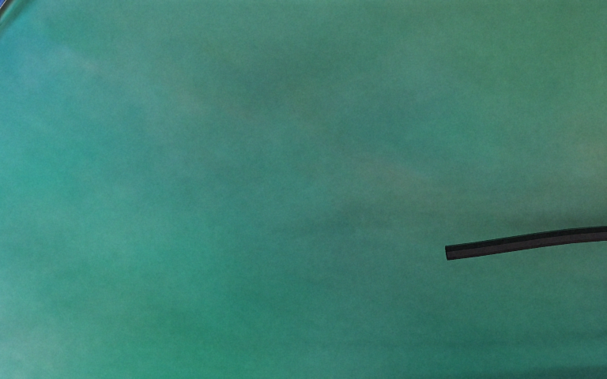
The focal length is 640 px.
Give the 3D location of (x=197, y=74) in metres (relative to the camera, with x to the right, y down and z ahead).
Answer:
(-0.036, -0.039, 0.216)

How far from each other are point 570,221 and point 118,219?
204 mm

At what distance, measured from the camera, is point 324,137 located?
0.215 m

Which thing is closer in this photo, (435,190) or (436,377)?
(435,190)

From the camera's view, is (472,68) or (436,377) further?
(436,377)

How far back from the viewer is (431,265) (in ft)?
0.795

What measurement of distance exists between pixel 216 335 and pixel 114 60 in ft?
0.612

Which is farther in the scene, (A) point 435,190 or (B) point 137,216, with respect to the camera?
(B) point 137,216

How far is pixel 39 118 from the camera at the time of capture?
271 millimetres

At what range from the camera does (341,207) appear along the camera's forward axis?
0.237m

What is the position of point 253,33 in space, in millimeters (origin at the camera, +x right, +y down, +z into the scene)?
(-15, -47, 194)

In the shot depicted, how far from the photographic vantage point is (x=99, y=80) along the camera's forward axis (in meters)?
0.238

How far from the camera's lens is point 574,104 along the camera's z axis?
17.0 cm

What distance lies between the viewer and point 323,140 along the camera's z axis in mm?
216

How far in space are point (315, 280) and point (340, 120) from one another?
97mm

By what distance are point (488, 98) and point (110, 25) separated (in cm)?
12.5

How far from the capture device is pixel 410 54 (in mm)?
178

